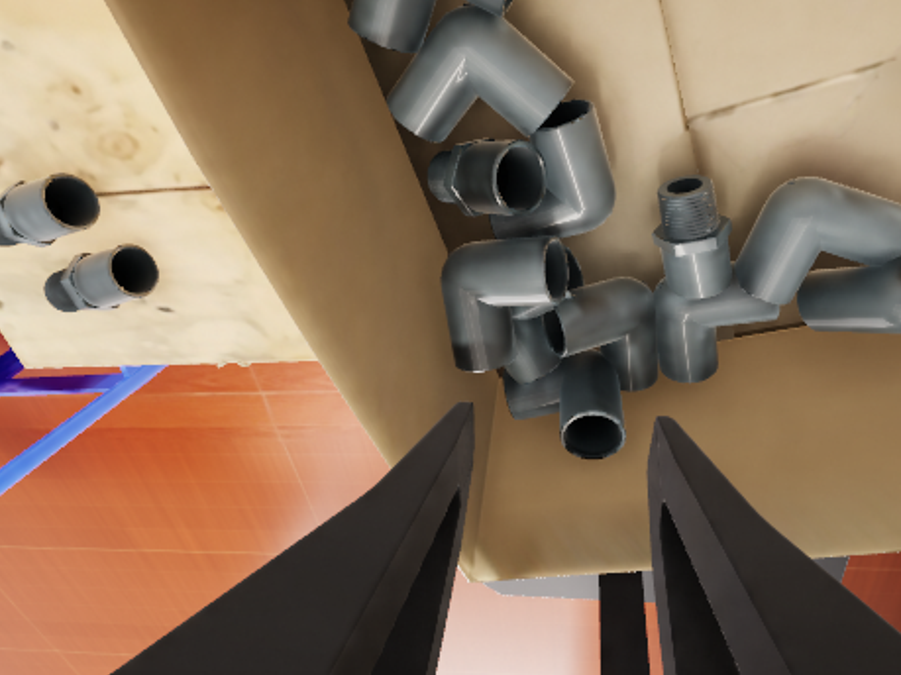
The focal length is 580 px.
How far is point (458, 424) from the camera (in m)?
0.10
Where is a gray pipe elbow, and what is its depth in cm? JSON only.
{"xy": [841, 224], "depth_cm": 20.3}
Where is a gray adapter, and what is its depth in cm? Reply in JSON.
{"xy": [705, 256], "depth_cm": 21.4}
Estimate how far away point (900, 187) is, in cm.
22.4
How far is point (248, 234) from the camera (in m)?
0.14
